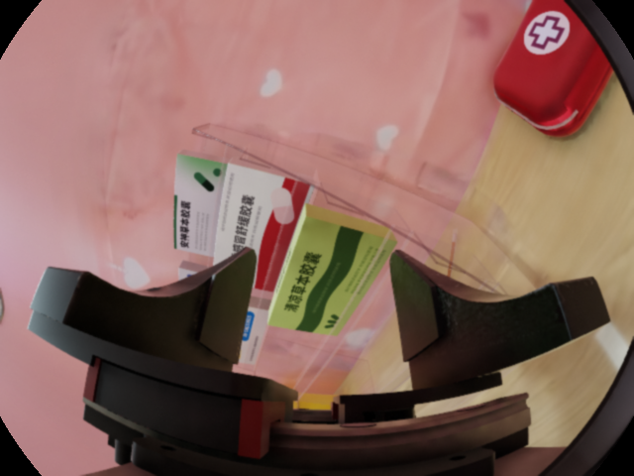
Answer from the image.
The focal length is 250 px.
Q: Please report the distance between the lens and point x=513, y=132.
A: 21.4cm.
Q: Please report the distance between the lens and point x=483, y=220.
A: 25.0cm.
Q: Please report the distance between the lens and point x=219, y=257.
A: 22.7cm.
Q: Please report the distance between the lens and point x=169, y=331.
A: 6.4cm.
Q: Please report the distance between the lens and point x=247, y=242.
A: 21.9cm.
